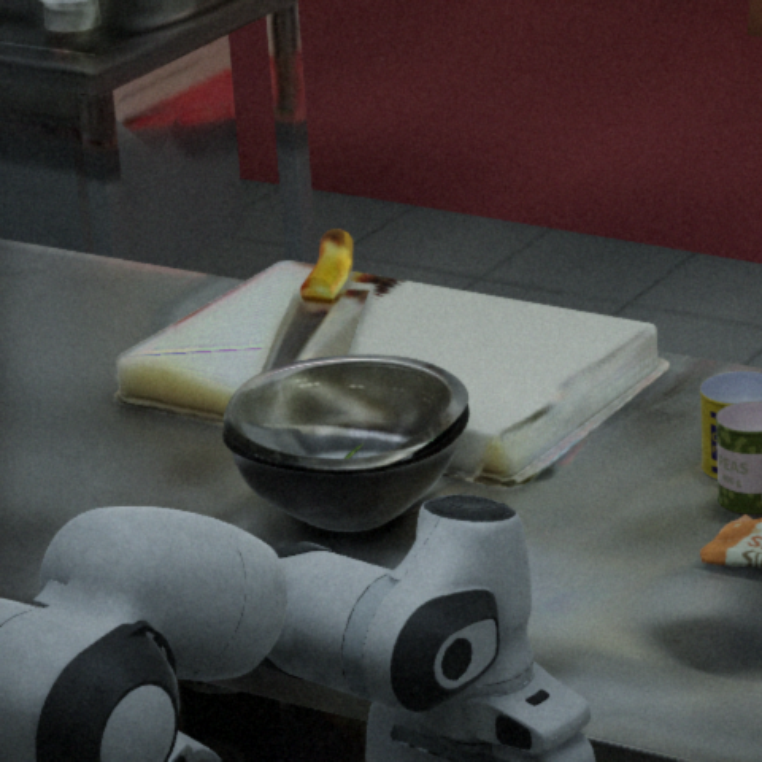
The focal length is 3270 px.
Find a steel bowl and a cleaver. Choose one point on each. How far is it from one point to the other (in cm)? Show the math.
Steel bowl: pixel (351, 405), depth ~ 306.4 cm
Cleaver: pixel (307, 323), depth ~ 331.8 cm
Gap across the image ~ 10.0 cm
Depth gap = 331.8 - 306.4 = 25.4 cm
Straight-line distance = sqrt(gap across the image**2 + depth gap**2) = sqrt(10.0**2 + 25.4**2) = 27.3 cm
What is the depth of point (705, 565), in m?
2.896
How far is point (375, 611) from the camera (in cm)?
235.2
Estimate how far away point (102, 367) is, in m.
3.385
